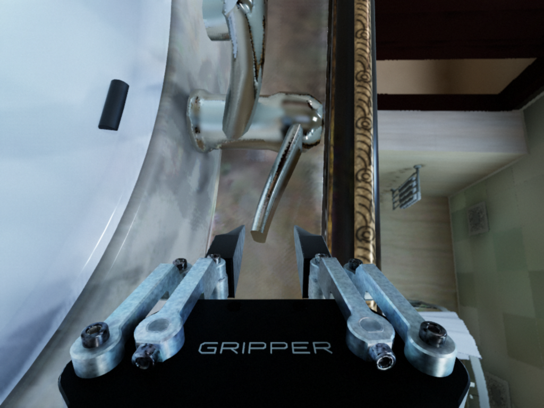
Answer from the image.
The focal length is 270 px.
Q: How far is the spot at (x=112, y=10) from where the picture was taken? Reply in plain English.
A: Looking through the camera, the spot at (x=112, y=10) is about 21.5 cm away.
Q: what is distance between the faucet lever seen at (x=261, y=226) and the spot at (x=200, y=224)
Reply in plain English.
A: The distance of the faucet lever seen at (x=261, y=226) from the spot at (x=200, y=224) is about 12.4 cm.
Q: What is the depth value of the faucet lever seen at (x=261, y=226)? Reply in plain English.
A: From the viewpoint of this photo, the faucet lever seen at (x=261, y=226) is 17.9 cm away.
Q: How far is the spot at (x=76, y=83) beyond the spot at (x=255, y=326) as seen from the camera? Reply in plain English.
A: The spot at (x=76, y=83) sits deeper in the scene than the spot at (x=255, y=326), by 13.2 cm.
